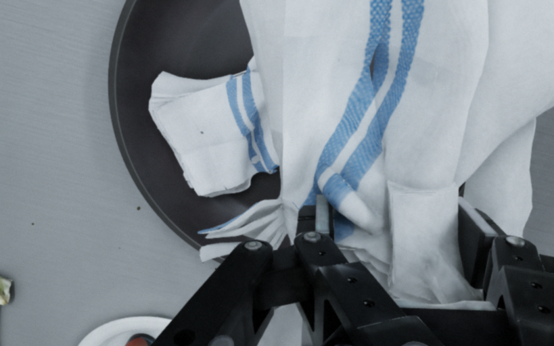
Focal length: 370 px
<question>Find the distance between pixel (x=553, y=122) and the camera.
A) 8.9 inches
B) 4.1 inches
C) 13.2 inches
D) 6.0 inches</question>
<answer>C</answer>
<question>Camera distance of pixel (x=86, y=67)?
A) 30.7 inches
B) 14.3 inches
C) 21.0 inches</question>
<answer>B</answer>
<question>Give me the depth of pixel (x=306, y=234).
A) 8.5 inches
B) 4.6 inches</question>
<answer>B</answer>
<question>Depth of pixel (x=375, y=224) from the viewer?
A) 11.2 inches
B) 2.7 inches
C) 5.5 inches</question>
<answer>C</answer>
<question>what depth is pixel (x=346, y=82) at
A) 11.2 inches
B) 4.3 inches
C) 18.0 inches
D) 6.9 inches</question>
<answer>D</answer>
